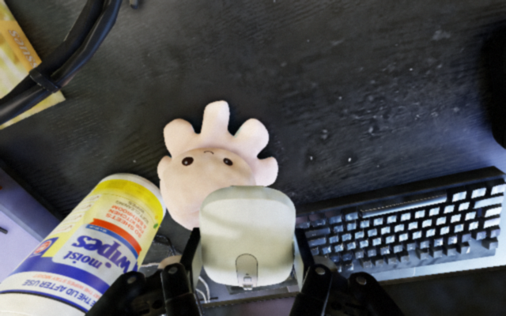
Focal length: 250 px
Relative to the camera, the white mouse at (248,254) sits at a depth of 14.6 centimetres.
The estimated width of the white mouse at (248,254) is 5.6 centimetres.
